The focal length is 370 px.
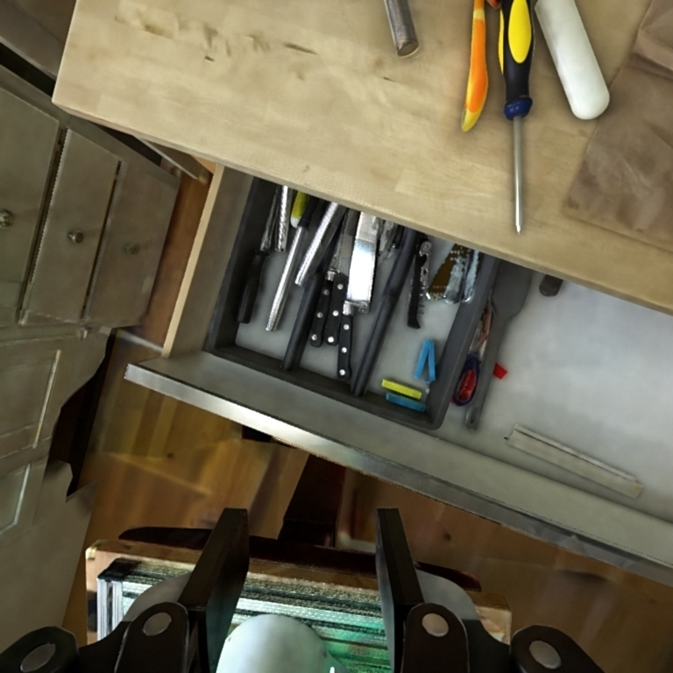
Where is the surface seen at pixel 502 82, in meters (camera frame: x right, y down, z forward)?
(0.150, -0.229, 0.339)

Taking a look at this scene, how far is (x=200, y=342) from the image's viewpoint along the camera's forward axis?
1.888 feet

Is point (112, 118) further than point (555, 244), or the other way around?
point (112, 118)

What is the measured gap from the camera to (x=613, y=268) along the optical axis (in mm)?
340

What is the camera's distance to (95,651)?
75 millimetres

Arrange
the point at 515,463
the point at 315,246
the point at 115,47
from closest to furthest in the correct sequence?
1. the point at 115,47
2. the point at 315,246
3. the point at 515,463

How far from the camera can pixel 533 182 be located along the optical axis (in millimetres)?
342

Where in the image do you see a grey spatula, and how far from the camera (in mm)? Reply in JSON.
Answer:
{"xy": [518, 278], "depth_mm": 523}

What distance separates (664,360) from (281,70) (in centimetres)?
60.7

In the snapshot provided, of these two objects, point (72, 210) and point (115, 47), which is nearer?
point (115, 47)

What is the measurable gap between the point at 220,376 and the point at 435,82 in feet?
1.343

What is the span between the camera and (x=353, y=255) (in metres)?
0.531

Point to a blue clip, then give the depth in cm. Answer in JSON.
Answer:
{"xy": [422, 358], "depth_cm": 52.9}

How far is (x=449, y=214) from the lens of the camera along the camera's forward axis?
0.352 m

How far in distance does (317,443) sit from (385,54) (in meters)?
0.396

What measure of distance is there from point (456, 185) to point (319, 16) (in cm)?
20.4

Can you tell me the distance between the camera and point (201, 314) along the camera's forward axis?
54.5 cm

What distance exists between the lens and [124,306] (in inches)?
46.65

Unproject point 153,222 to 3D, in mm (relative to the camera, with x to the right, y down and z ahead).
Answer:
(-579, -362, 1188)
